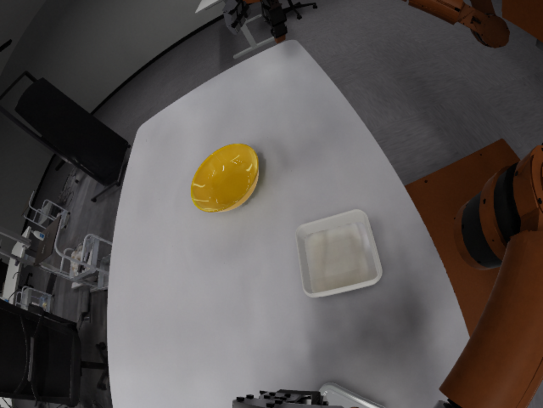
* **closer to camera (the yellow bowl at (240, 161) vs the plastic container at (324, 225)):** plastic container
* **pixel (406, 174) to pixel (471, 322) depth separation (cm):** 63
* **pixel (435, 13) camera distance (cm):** 32
